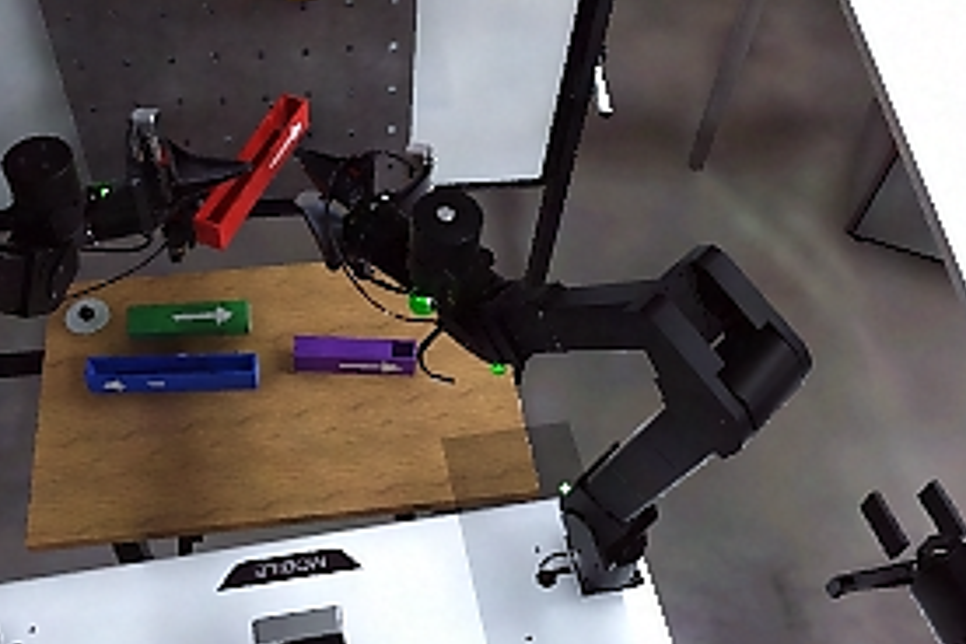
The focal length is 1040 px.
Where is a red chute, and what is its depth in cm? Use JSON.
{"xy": [215, 211], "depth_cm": 99.9}
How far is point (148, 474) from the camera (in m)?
1.120
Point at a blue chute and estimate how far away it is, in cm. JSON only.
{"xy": [183, 365], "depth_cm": 118.8}
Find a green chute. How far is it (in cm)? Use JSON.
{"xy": [218, 316], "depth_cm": 121.3}
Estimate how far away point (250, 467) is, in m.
1.128
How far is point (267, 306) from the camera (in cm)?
126.3
